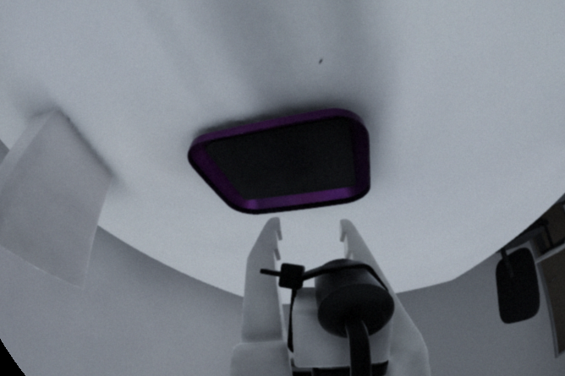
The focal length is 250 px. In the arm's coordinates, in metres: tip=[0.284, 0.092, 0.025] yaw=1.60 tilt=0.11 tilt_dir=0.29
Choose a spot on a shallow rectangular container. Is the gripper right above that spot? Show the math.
Shallow rectangular container: at (234, 159)
Where the gripper would land: (308, 151)
Offset right in the picture ≈ -0.046 m
Offset up in the picture ≈ -0.007 m
Picture right, in the arm's axes = (cos(yaw), sin(yaw)) = (cos(1.60), sin(1.60)) = (-0.029, 1.000)
Picture up, in the arm's axes = (-sin(yaw), cos(yaw)) = (-1.000, -0.029)
Move = offset right × picture right + offset up × picture up = -0.046 × (-0.029, 1.000) + (-0.007) × (-1.000, -0.029) = (0.008, -0.046) m
New position = tip + move = (0.284, 0.092) + (0.008, -0.046) = (0.292, 0.046) m
Length of the move = √(0.008² + (-0.046)²) = 0.047 m
Lined up (within 0.02 m)? 0.047 ≥ 0.02, so no
